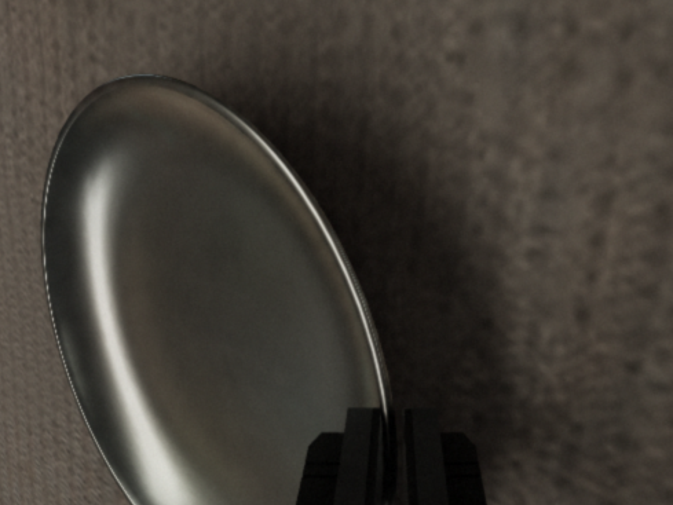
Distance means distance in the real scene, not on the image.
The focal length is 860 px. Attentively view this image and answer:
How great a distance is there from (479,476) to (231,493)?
0.349 ft

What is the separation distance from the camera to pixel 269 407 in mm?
220

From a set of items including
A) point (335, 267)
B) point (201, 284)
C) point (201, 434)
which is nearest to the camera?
point (335, 267)

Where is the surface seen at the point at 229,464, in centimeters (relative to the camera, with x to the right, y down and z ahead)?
(-2.9, 5.8, 24.1)

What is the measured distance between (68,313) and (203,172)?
0.265 feet

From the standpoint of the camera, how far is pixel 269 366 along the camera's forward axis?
215 mm

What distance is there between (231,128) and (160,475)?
12.0 centimetres

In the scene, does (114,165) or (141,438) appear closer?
(114,165)

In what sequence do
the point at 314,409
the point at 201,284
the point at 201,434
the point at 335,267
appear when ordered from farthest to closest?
1. the point at 201,434
2. the point at 201,284
3. the point at 314,409
4. the point at 335,267

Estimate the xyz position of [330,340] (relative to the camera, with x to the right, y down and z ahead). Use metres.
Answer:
(-0.001, 0.020, 0.195)

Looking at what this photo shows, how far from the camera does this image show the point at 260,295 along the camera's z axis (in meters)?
0.210

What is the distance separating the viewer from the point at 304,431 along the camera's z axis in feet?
0.694

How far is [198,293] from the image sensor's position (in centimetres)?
22.9

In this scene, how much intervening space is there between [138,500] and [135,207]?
8.8 centimetres

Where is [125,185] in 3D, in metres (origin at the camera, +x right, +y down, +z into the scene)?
(-0.057, -0.019, 0.239)

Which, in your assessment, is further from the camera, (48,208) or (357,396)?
(48,208)

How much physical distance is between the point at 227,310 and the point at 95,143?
0.191ft

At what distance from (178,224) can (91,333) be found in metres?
0.061

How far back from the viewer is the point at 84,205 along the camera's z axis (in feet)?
0.819

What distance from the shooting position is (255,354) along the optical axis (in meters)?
0.218

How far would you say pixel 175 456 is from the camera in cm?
25.8

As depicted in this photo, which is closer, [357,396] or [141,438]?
[357,396]

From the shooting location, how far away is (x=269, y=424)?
222 millimetres
